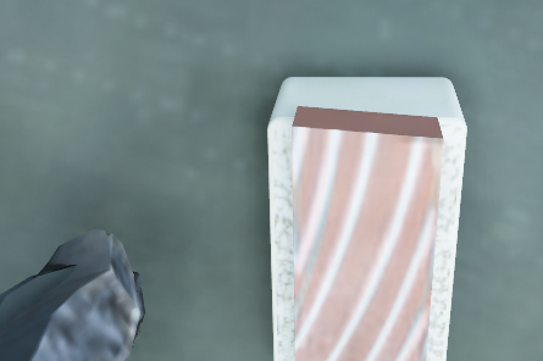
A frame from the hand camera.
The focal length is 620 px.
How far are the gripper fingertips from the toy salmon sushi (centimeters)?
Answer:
2.0
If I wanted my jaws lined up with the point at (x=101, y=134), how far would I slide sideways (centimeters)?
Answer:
5.4 to the left
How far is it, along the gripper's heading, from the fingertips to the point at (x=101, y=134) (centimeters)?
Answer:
4.3
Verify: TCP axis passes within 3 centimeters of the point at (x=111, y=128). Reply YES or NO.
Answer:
NO
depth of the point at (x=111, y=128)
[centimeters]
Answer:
13.4
